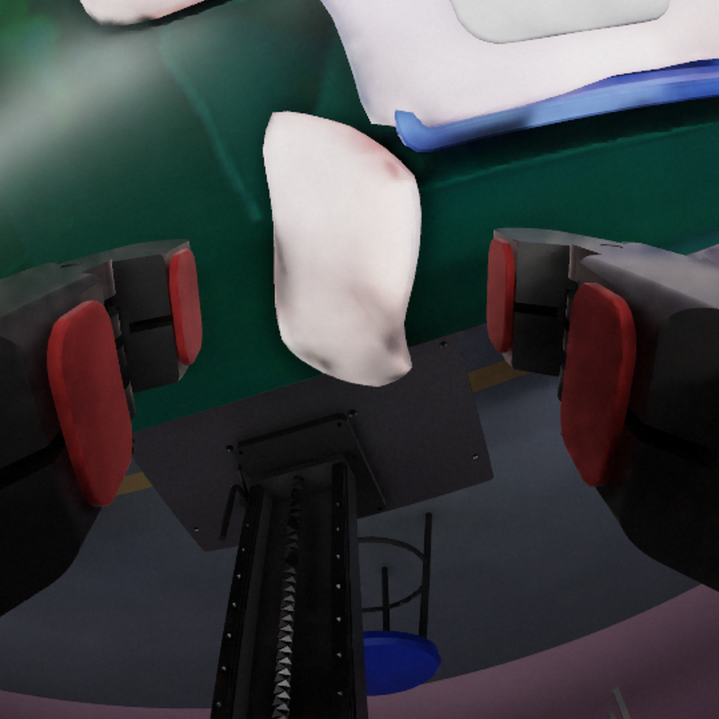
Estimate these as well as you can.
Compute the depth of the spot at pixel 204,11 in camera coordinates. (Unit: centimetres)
Close to 16 centimetres.
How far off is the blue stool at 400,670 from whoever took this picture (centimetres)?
I'd say 93 centimetres.
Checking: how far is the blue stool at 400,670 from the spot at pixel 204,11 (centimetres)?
Roughly 115 centimetres.
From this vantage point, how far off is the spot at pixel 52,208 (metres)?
0.20 metres or so.
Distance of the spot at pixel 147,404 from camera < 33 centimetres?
Yes
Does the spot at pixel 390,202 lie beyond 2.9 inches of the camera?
Yes
